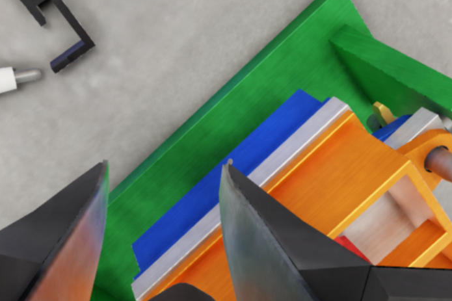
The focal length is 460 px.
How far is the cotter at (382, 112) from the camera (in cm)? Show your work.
Actual size ≈ 1.3 cm
Opposite edges: (375, 101), (389, 123)
Size in the image = √((389 − 375)² + (123 − 101)²) = 26 px
Distance from the camera = focal length × actual size ÷ size in the image = 460 × 1.3 ÷ 26 = 23.0 cm
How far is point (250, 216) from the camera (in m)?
0.101
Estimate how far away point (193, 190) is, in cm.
22.6
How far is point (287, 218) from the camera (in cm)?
9.7
